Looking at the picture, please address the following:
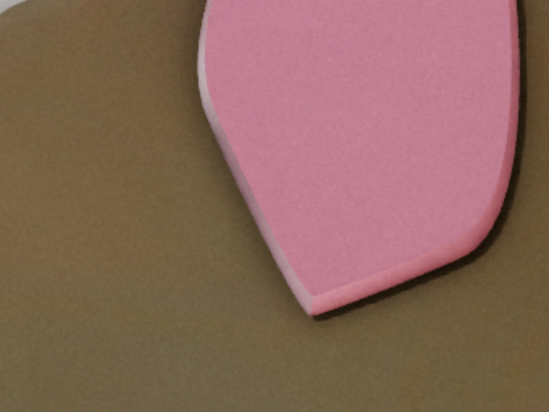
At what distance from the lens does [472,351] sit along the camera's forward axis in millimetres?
664

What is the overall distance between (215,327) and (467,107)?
9.4cm

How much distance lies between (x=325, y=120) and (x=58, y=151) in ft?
0.255

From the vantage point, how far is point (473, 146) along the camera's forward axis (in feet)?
2.241

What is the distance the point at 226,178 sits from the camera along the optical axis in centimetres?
69.3

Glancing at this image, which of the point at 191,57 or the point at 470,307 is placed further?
the point at 191,57

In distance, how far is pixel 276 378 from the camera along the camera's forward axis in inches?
26.20

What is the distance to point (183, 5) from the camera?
2.367 feet

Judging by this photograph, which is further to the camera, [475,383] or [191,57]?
[191,57]

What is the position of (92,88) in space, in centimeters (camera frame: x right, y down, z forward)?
(-5.3, -3.4, 71.1)

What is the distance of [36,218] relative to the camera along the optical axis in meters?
0.694

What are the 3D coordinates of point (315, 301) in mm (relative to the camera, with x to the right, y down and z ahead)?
(11, 26, 668)

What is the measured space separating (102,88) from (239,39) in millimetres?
42

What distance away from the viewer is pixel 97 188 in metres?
0.697

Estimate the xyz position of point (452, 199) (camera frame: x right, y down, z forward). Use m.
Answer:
(0.049, -0.002, 0.677)

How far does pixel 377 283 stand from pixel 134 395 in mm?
73

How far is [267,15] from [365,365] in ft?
0.365

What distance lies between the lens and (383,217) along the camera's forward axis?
677mm

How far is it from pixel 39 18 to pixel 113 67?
2.9cm

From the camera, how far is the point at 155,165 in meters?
0.698
